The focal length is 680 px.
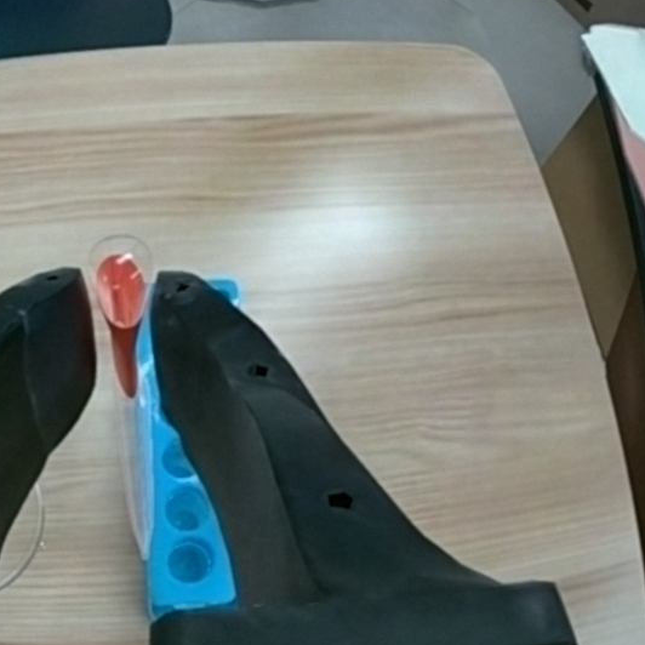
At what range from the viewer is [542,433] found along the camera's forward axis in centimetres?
40.4

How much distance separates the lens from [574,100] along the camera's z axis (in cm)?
162.2

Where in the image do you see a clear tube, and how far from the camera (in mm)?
[127,261], 94 mm

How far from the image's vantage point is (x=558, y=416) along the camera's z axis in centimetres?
41.0

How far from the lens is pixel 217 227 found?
0.416m

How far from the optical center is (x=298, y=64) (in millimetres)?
485

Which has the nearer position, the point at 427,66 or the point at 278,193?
the point at 278,193

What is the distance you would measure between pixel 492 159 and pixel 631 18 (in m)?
1.512

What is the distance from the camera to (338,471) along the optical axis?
0.195 ft

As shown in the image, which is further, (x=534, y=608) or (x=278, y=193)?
(x=278, y=193)

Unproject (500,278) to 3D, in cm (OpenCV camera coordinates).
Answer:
(11.8, -2.8, 44.1)

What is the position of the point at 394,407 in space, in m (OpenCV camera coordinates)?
(0.042, 0.049, 0.391)

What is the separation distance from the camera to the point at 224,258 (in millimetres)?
408

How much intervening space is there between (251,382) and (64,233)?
35.5 cm

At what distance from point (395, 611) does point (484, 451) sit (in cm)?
36.5

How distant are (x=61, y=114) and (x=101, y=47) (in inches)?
18.49

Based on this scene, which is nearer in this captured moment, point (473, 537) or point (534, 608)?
point (534, 608)

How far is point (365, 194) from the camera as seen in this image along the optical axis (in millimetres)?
447
